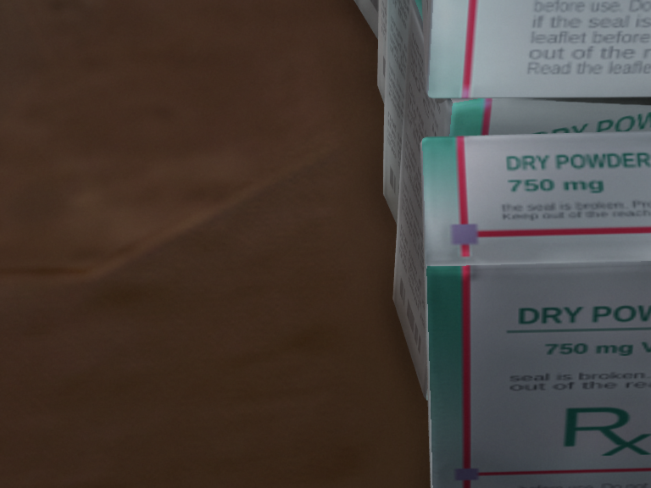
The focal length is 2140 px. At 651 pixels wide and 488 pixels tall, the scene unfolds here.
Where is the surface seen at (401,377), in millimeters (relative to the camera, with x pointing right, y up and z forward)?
(18, -32, 511)

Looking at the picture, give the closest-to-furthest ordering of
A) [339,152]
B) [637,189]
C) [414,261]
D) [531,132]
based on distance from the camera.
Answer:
[637,189]
[531,132]
[414,261]
[339,152]

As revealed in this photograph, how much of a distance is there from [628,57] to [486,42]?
1.08 inches

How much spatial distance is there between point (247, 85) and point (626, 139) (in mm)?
183

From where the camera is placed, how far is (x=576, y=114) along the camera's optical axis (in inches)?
16.79

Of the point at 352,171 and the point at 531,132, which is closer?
the point at 531,132

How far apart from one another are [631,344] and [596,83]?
0.051 metres

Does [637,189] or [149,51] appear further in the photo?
[149,51]

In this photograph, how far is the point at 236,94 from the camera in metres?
0.569

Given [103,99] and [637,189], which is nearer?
[637,189]

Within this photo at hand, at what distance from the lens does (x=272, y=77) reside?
0.573 m

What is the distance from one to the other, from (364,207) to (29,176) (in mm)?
88

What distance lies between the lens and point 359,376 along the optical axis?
51.2 centimetres

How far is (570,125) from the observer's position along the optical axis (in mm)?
429

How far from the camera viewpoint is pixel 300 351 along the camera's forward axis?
51.7 cm

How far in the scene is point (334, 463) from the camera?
0.497 m

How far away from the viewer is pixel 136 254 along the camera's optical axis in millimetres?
538

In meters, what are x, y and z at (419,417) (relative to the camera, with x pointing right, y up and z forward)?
(0.022, -0.041, 0.504)

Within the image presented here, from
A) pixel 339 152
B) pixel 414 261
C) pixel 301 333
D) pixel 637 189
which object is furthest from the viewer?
pixel 339 152

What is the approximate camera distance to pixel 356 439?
1.644 feet

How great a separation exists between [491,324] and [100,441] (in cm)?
13.1

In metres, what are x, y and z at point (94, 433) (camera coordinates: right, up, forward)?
(-0.055, -0.045, 0.505)

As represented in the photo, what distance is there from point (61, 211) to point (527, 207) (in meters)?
0.181
